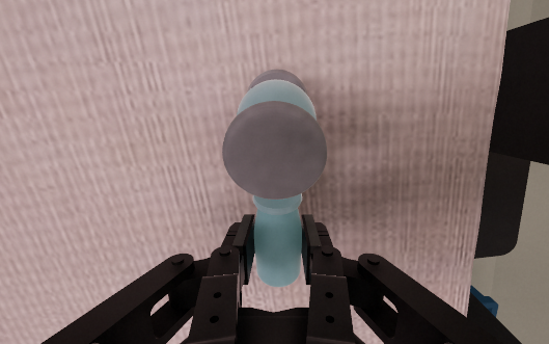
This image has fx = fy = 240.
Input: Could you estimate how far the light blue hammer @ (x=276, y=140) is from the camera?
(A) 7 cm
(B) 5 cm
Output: A
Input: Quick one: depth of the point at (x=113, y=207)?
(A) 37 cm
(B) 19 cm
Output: B
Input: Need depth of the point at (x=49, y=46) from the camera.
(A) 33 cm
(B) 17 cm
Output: B
